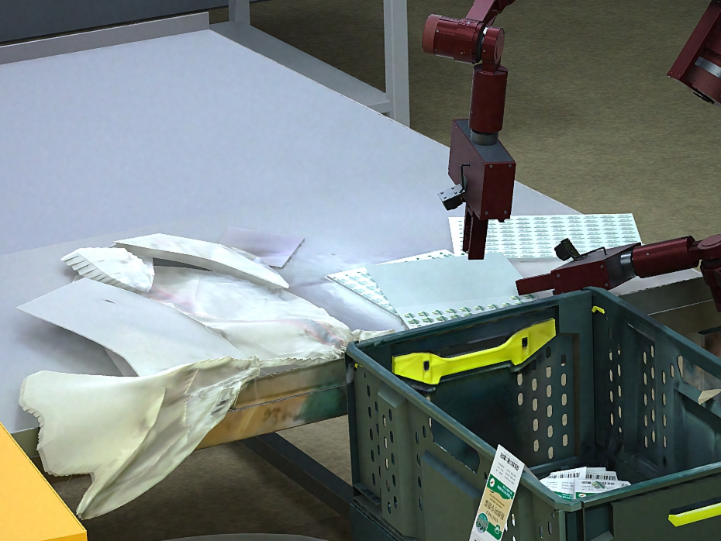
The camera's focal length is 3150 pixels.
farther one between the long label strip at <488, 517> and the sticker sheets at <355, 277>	sticker sheets
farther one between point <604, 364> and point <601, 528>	point <604, 364>
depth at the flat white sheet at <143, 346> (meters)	4.33
